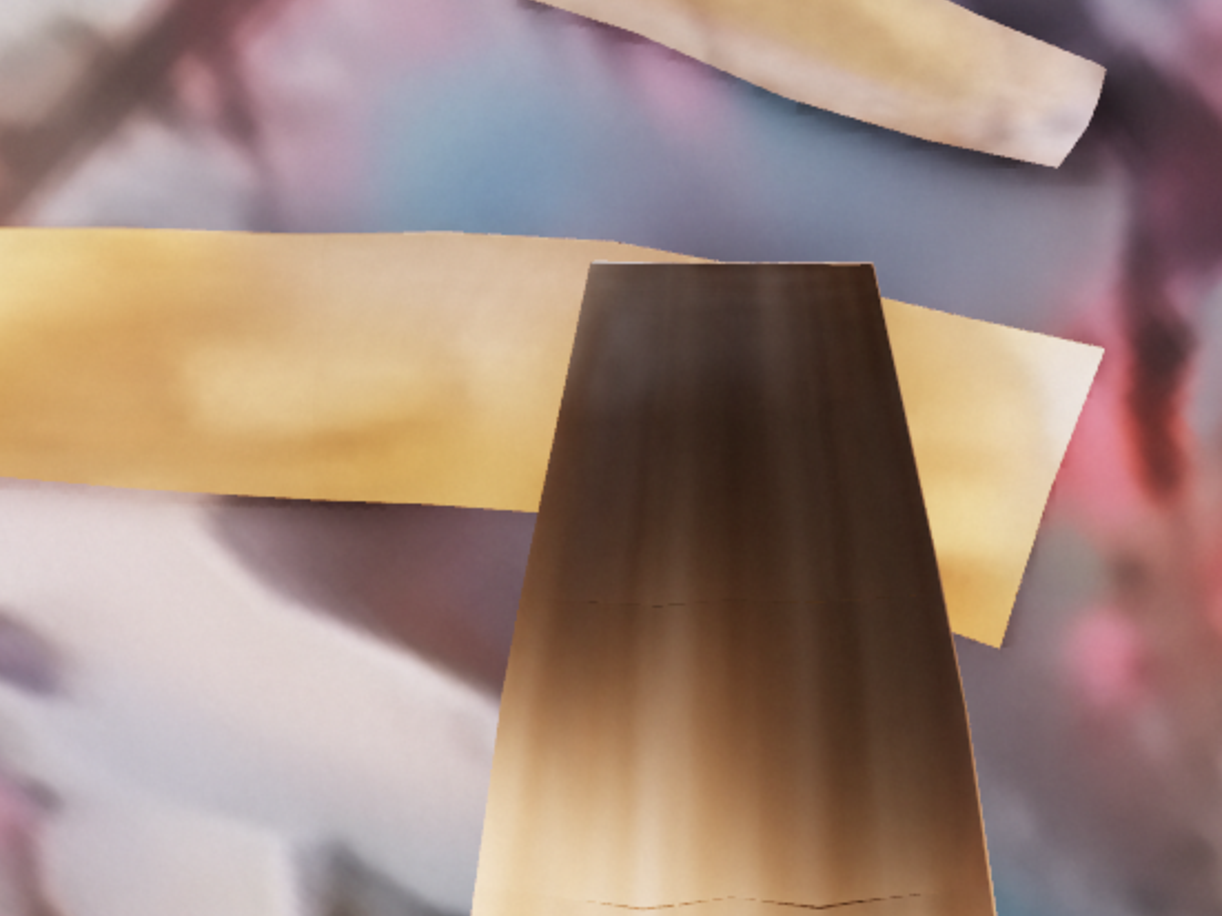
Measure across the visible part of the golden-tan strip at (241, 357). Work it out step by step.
Real size ~ 2.2 cm
Edges: (234, 494), (248, 233)
Size in the image = sqrt((248 - 234)**2 + (494 - 233)**2) = 261 px
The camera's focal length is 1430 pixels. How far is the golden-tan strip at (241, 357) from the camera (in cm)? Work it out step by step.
Distance = focal length * real size / size in the image = 1430 * 2.2 / 261 = 12.1 cm
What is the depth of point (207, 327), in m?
0.11
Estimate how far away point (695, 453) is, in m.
0.08
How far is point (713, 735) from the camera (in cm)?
8.1
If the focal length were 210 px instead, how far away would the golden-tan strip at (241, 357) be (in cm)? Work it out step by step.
Distance = focal length * real size / size in the image = 210 * 2.2 / 261 = 1.8 cm
